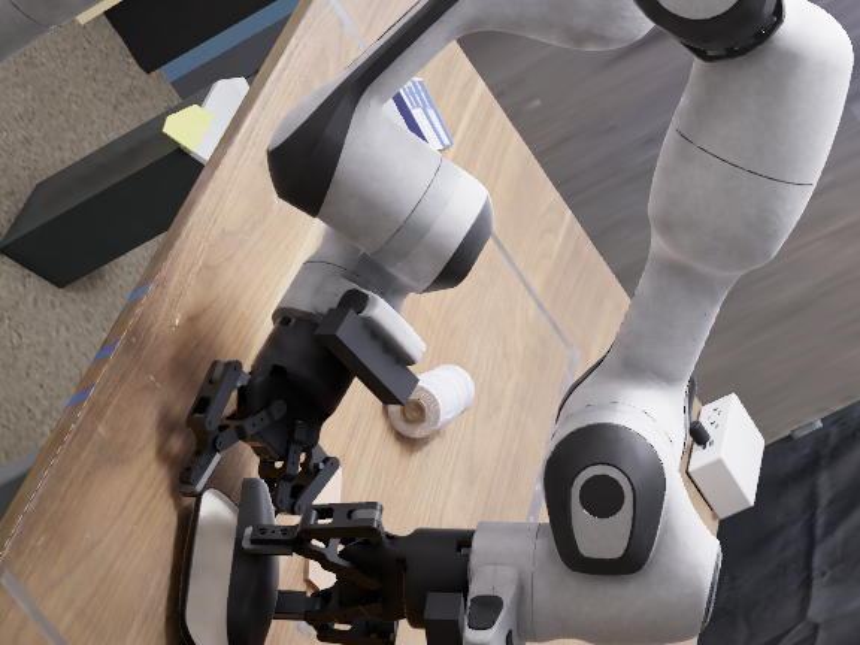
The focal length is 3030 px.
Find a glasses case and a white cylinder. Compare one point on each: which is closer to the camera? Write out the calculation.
Glasses case: at (241, 591), depth ≈ 218.9 cm
White cylinder: at (435, 396), depth ≈ 264.3 cm
Depths: 218.9 < 264.3
Answer: glasses case
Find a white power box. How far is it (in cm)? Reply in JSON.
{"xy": [709, 465], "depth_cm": 321.5}
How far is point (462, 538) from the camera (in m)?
2.210
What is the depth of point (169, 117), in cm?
381.2
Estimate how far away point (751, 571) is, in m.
3.291
